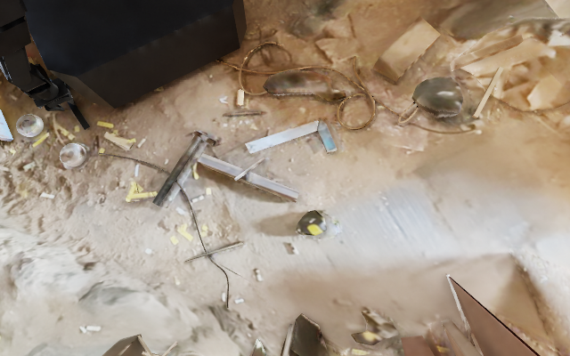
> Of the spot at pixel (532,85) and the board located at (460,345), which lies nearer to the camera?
board located at (460,345)
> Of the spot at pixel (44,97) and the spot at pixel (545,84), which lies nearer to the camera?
spot at pixel (44,97)
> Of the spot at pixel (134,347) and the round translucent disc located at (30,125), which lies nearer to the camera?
spot at pixel (134,347)
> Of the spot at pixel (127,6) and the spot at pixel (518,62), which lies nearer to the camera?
spot at pixel (127,6)
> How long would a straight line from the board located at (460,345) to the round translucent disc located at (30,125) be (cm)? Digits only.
146
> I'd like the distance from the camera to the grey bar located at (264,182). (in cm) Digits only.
99
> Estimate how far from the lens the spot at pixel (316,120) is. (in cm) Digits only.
109
